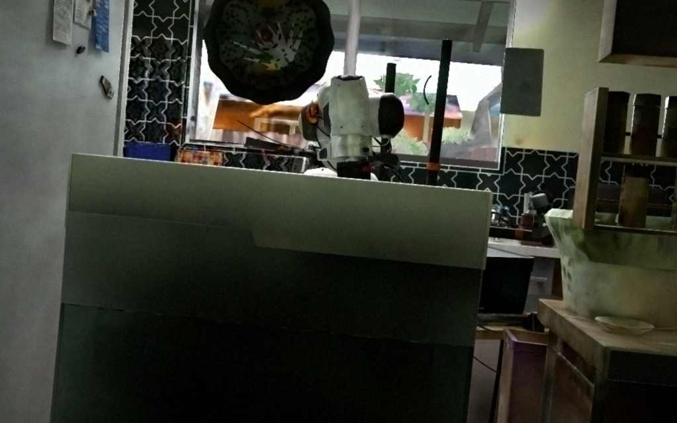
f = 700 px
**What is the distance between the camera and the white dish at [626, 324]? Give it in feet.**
around 4.4 feet

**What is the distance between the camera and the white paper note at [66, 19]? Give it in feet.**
around 5.4 feet

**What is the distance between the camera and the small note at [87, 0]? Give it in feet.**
around 5.7 feet

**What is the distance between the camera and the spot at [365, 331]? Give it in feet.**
around 4.0 feet

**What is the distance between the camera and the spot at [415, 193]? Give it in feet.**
around 4.0 feet

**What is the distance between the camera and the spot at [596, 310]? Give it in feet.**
around 4.5 feet

